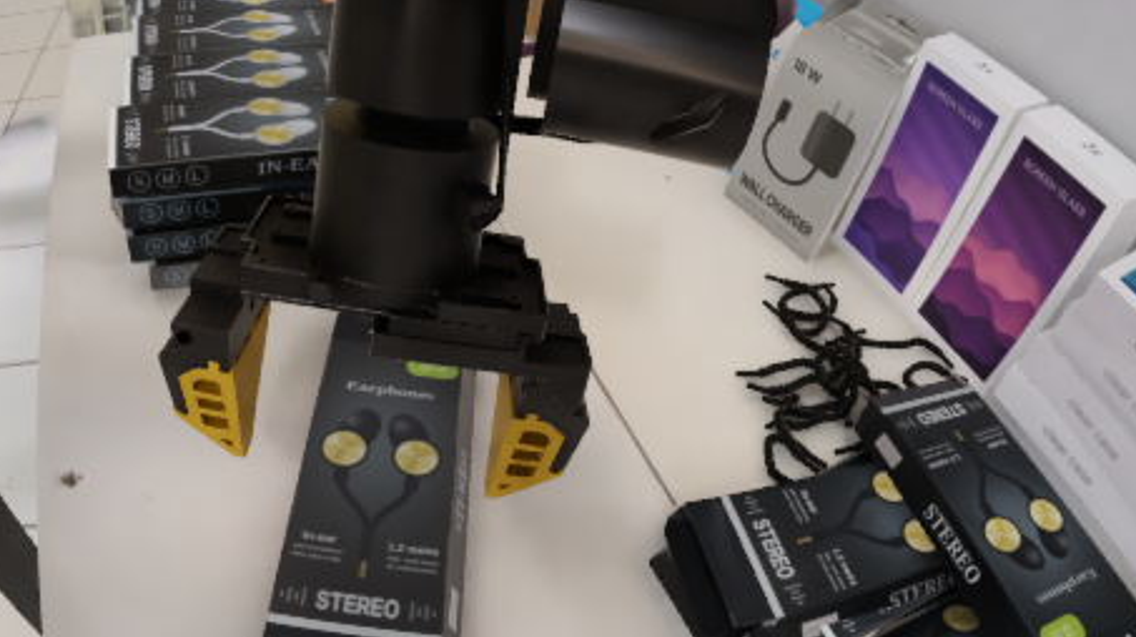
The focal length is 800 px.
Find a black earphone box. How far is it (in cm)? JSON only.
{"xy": [387, 605], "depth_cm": 30.5}
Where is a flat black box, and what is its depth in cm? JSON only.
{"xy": [841, 550], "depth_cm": 33.1}
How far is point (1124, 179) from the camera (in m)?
0.353
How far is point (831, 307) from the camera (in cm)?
49.8
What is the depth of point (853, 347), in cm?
46.5
